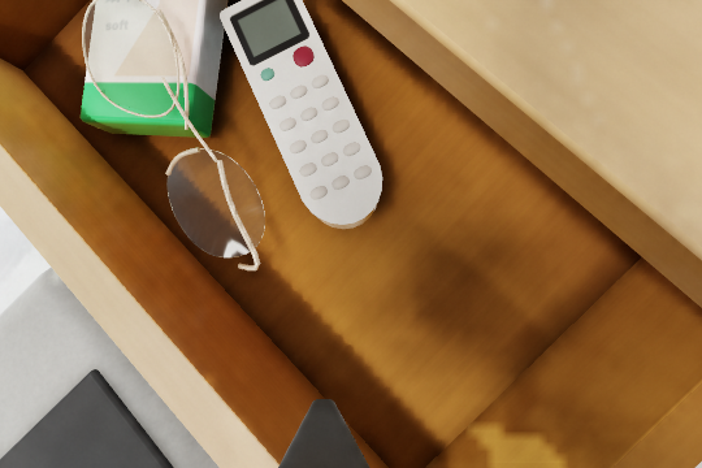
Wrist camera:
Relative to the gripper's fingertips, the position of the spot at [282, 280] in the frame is higher.
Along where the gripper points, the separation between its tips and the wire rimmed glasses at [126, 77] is 102 mm.
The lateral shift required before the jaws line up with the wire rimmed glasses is 95 mm left.
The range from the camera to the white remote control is 149 mm.
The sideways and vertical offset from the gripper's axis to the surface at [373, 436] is 25 mm right and 74 mm down.
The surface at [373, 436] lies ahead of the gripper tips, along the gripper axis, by 69 mm.
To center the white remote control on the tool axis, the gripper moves 14 mm left and 91 mm up.
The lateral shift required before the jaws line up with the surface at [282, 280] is 21 mm left.
